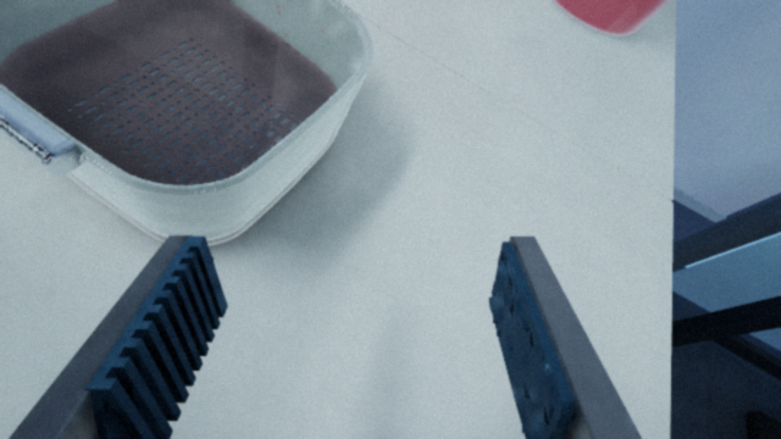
the point at (x=14, y=124) distance (gripper tips) = 136 mm
the translucent colander located at (x=305, y=33) ahead of fingertips along the gripper's axis = 189 mm
jaw tip to the point at (x=471, y=21) distance = 362 mm
